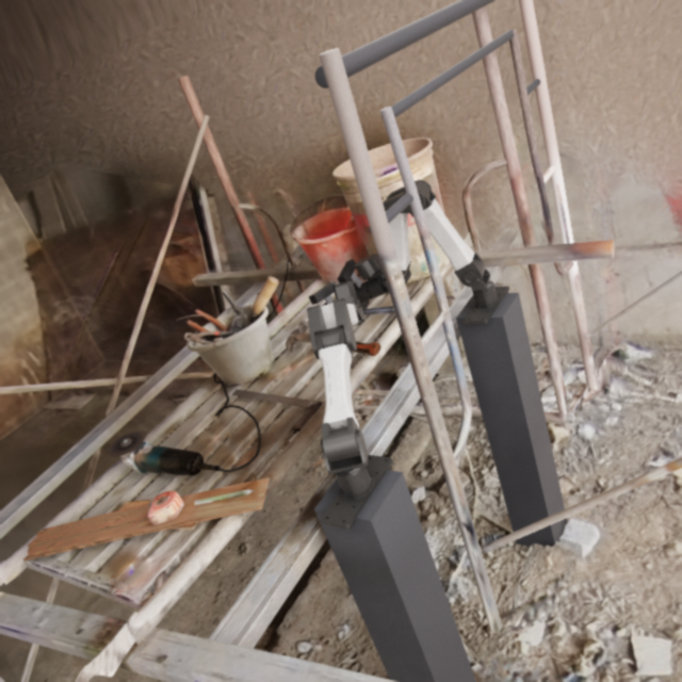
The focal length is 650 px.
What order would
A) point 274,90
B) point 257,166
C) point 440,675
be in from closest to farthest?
point 440,675 < point 274,90 < point 257,166

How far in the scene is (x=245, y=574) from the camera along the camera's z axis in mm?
2548

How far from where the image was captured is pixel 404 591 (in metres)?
1.350

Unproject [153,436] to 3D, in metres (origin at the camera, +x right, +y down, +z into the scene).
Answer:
(-0.520, 0.265, 1.796)

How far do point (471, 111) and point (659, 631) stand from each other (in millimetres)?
1995

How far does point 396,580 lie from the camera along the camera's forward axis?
4.348ft

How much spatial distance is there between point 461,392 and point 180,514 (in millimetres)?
796

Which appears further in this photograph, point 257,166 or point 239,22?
point 257,166

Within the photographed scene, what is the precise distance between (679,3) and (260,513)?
2493mm

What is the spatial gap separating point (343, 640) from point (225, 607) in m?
0.554

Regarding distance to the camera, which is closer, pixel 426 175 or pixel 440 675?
pixel 440 675

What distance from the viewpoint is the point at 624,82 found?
7.737ft

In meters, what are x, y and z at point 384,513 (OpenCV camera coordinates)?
(0.086, 0.342, 1.283)

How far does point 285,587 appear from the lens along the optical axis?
1.266 meters

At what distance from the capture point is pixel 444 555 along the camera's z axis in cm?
230.4

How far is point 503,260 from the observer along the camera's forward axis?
7.143 feet

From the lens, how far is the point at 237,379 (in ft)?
6.209
